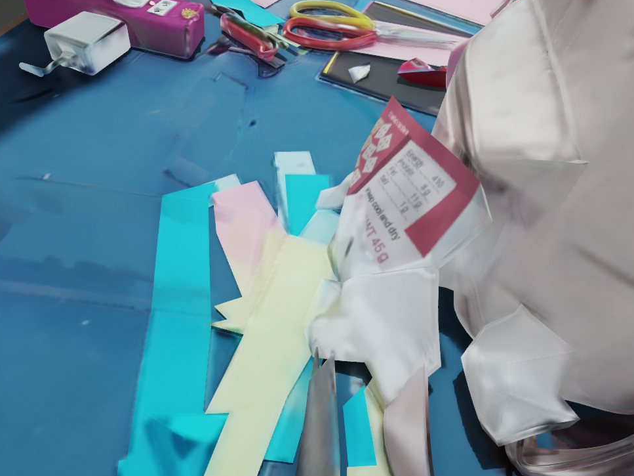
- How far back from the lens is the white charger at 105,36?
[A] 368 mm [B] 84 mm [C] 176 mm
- A
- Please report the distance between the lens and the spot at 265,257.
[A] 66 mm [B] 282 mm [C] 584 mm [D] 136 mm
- B
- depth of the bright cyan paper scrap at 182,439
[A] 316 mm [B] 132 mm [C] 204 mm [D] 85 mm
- C
